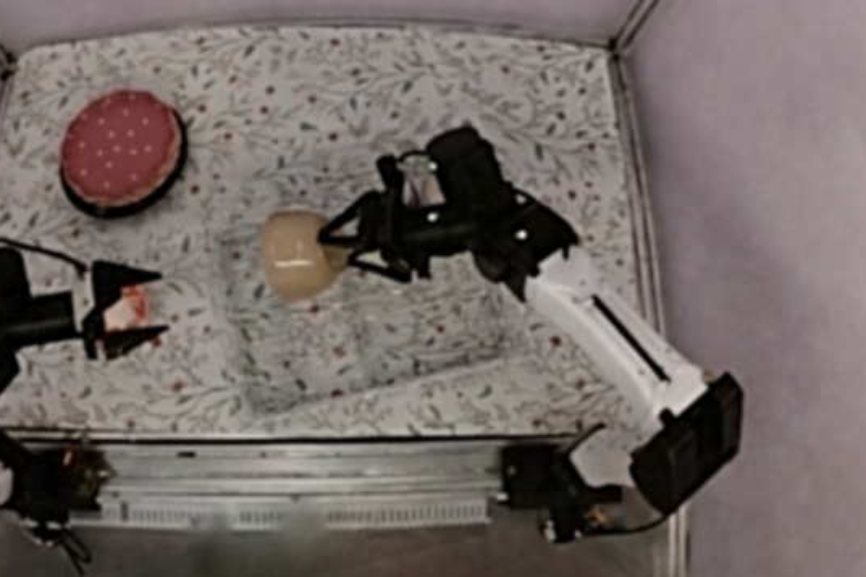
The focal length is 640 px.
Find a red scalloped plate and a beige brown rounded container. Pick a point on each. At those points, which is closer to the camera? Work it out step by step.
Red scalloped plate: pixel (110, 146), depth ≈ 89.1 cm
Beige brown rounded container: pixel (296, 235), depth ≈ 68.8 cm
Comparison: 68.8 < 89.1
Closer: beige brown rounded container
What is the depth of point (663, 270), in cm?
103.5
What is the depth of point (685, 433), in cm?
46.5
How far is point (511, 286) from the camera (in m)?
0.590
